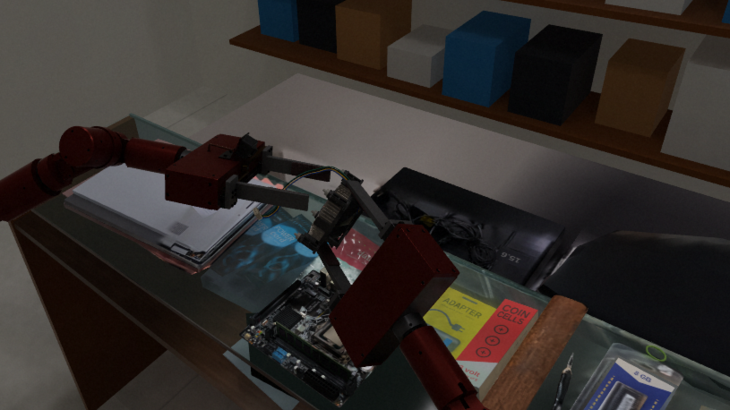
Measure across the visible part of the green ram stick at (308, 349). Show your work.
Real size: about 12.6 cm
Edge pixels: (276, 328), (350, 377)
Size in pixels = sqrt((350 - 276)^2 + (377 - 328)^2) = 89 px
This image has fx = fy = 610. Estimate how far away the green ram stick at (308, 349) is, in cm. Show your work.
Distance from the camera = focal length * real size / size in pixels = 610 * 12.6 / 89 = 86.4 cm
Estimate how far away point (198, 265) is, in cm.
97.5
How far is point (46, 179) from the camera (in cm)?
84.5
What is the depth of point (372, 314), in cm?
69.3
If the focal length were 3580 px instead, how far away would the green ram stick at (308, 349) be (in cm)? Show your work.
Distance from the camera = focal length * real size / size in pixels = 3580 * 12.6 / 89 = 506.8 cm
